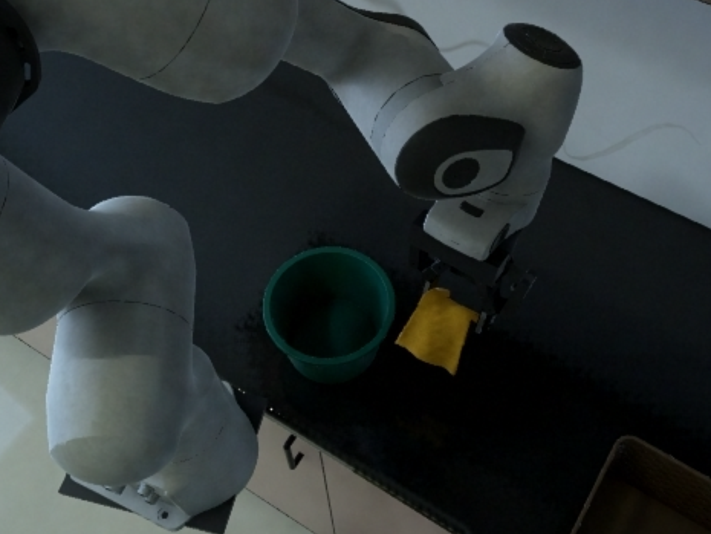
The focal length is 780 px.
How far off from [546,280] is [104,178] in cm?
67.7

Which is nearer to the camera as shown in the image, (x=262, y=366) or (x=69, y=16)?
(x=69, y=16)

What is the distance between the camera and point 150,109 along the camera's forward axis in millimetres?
1278

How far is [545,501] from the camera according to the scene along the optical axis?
0.941 metres

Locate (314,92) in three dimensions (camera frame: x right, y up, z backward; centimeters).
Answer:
(-6.7, 28.7, -129.2)

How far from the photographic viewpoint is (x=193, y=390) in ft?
2.211

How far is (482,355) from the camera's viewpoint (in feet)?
3.418

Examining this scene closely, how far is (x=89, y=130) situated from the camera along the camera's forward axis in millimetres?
1256

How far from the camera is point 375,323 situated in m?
1.058

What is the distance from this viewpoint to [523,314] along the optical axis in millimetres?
1073

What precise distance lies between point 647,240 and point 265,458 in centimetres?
72.3

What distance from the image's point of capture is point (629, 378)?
1.021 meters

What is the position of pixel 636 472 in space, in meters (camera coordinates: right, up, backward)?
(0.334, -0.243, -0.921)

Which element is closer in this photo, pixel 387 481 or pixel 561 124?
pixel 561 124

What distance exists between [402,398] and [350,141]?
0.436m

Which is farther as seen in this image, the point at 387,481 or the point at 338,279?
the point at 338,279

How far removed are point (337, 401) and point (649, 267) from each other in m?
0.485
